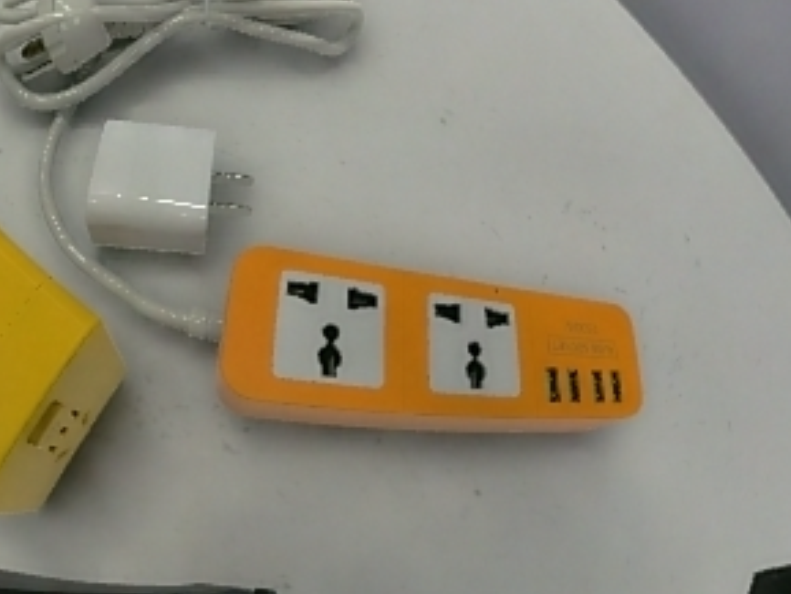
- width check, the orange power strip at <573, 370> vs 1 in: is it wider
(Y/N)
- Y
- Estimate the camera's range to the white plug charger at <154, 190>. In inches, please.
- Approximately 6.1 in.
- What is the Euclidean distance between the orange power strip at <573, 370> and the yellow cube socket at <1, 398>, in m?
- Roughly 0.183 m.
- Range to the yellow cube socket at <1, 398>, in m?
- I'd say 0.084 m.
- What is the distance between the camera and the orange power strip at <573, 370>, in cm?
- It's roughly 19.5 cm from the lens.
